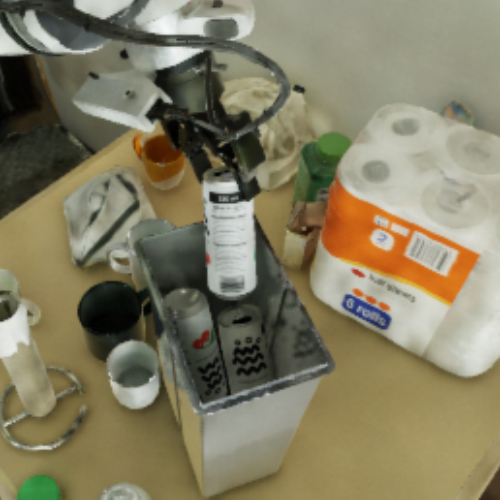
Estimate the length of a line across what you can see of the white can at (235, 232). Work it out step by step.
Actual size ≈ 5.4 cm
Endpoints: (205, 234), (253, 232)
Size in pixels = √((253 - 205)² + (234 - 232)²) = 48 px
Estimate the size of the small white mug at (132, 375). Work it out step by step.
Actual size ≈ 10.0 cm
Endpoints: (132, 341), (132, 408)
Size in pixels = 408 - 341 = 67 px
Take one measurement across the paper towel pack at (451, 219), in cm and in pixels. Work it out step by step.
Actual size ≈ 35.8 cm
Endpoints: (402, 346), (487, 131)
Size in pixels = √((487 - 402)² + (346 - 131)²) = 231 px
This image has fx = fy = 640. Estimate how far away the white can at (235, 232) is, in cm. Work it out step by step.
Depth = focal length × actual size / size in pixels = 640 × 5.4 / 48 = 72.0 cm
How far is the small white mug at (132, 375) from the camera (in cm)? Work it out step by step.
Depth = focal length × actual size / size in pixels = 640 × 10.0 / 67 = 95.5 cm
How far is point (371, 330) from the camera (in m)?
1.067
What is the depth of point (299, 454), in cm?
93.8
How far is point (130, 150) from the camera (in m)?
1.356
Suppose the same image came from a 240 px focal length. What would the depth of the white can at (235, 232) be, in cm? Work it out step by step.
Depth = focal length × actual size / size in pixels = 240 × 5.4 / 48 = 27.0 cm
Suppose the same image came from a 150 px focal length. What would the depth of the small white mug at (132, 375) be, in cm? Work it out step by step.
Depth = focal length × actual size / size in pixels = 150 × 10.0 / 67 = 22.4 cm
